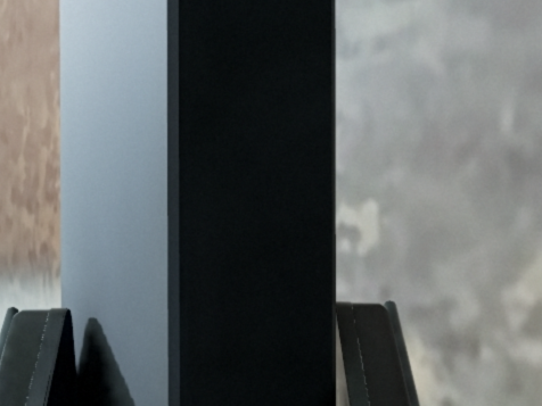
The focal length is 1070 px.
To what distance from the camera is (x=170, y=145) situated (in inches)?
3.77

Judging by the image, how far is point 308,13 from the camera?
0.330 feet

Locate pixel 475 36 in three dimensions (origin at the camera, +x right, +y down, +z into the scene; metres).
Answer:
(0.053, -0.043, 0.275)

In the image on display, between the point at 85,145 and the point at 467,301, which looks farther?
the point at 467,301

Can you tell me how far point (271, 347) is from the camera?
10.1cm

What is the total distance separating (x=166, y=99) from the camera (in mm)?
96

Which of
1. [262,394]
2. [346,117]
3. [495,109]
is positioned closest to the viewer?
[262,394]

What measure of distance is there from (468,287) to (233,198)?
0.193 meters

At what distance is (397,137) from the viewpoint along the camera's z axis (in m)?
0.303

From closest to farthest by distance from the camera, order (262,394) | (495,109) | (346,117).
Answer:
1. (262,394)
2. (495,109)
3. (346,117)

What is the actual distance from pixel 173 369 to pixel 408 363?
0.082 ft

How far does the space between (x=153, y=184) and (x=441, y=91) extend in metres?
0.198

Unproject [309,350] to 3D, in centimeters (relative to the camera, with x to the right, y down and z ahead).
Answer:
(0.4, 1.4, 10.3)

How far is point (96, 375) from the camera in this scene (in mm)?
116

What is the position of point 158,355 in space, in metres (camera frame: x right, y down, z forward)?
(-0.010, 0.014, 0.099)

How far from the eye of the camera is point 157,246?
0.099 m

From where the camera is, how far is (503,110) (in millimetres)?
268

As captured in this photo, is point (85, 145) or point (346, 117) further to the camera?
point (346, 117)

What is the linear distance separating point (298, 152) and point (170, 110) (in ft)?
0.044

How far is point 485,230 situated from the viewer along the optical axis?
10.87 inches

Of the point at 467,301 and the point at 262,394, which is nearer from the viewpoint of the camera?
the point at 262,394

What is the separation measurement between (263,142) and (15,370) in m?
0.034
